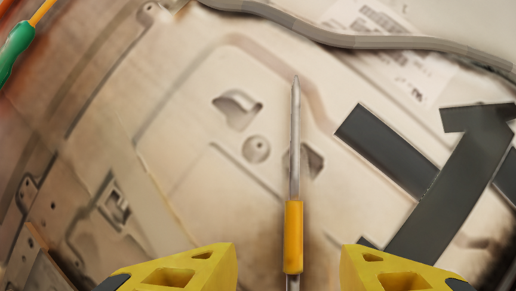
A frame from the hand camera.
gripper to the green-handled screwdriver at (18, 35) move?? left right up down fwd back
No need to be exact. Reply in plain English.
You'd move 21 cm to the left, 9 cm up and 11 cm forward.
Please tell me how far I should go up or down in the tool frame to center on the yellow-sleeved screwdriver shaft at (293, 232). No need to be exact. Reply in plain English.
In the gripper's own frame, the vertical correction needed to align with the yellow-sleeved screwdriver shaft at (293, 232) is 3 cm down.
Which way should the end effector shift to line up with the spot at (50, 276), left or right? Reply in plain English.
Left for the spot at (50, 276).
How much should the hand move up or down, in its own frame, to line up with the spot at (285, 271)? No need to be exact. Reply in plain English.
Moving 4 cm down aligns it.
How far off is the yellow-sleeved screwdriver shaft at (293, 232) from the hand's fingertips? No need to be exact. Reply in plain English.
Close to 5 cm.
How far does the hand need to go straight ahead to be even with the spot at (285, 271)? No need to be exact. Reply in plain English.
Roughly 3 cm ahead of the tips.
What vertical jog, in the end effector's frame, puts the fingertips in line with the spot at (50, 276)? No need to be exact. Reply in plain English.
The gripper's vertical error to the spot at (50, 276), expressed in its own frame, is 6 cm down.
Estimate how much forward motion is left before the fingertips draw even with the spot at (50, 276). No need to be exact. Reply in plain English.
About 2 cm.
